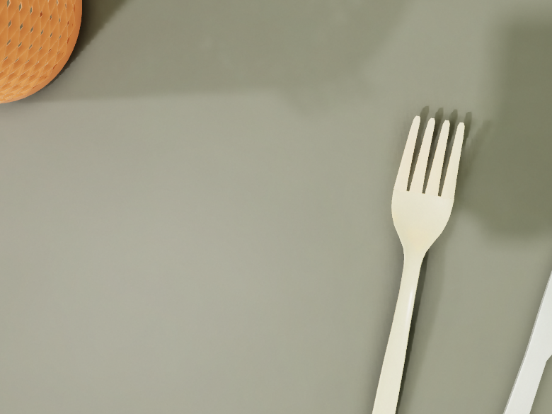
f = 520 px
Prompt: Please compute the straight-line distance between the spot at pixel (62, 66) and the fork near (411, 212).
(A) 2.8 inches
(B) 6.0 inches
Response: (B) 6.0 inches

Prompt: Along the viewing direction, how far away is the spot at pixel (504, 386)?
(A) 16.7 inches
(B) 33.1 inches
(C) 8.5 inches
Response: (C) 8.5 inches

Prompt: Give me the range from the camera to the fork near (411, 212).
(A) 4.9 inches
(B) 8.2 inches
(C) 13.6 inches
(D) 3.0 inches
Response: (B) 8.2 inches

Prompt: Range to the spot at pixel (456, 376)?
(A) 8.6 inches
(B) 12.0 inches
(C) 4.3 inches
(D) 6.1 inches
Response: (A) 8.6 inches

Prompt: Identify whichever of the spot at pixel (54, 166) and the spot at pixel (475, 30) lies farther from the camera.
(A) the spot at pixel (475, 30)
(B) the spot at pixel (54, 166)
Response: (B) the spot at pixel (54, 166)

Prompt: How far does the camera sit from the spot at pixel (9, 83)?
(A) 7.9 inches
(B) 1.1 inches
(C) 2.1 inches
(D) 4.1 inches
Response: (A) 7.9 inches

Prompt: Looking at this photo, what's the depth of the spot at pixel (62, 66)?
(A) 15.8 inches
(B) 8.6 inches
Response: (B) 8.6 inches

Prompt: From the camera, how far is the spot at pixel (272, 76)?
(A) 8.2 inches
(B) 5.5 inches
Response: (A) 8.2 inches

